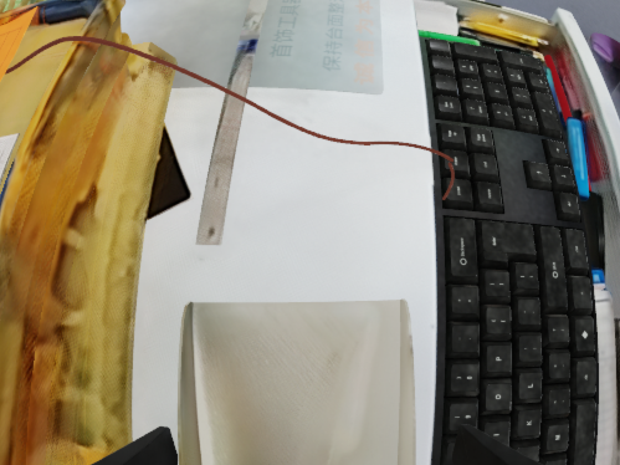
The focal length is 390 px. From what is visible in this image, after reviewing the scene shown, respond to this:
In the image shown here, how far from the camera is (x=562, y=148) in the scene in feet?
0.697

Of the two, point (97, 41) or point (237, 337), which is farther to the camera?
point (237, 337)

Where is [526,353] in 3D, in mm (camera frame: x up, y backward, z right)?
(-60, -168, 109)

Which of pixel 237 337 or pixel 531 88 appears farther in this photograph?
pixel 531 88

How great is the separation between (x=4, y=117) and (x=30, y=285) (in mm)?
57

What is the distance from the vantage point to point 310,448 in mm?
113

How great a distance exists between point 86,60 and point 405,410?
0.485ft

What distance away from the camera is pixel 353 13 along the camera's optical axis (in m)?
0.188

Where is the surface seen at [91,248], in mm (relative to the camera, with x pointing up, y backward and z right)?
(-4, -119, -75)

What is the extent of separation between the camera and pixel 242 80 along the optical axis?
16.5 cm

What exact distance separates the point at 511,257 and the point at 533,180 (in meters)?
0.053

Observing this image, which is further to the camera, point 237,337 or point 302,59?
point 302,59

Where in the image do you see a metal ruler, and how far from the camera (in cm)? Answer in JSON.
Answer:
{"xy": [213, 185], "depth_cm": 14.6}

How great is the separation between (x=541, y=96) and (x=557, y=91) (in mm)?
67

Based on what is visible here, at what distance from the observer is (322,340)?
0.126 metres

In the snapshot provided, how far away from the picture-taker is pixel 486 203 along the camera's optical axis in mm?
199

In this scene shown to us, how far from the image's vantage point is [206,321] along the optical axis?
0.129 meters

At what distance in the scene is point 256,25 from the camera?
180 millimetres
